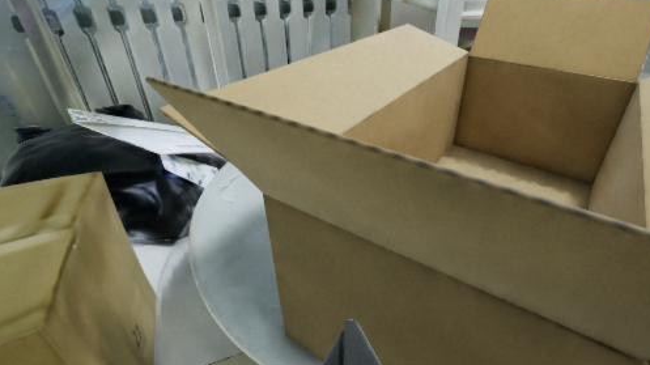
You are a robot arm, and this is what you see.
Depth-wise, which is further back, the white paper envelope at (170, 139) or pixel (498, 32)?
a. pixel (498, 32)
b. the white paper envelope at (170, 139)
b.
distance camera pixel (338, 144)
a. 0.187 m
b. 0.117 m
b.
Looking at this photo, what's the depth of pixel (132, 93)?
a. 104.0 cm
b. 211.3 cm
a.
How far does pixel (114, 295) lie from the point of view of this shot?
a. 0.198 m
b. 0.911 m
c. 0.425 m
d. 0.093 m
c.
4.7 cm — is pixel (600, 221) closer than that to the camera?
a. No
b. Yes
a.
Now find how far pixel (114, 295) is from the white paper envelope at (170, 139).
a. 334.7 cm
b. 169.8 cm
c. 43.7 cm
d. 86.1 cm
c.
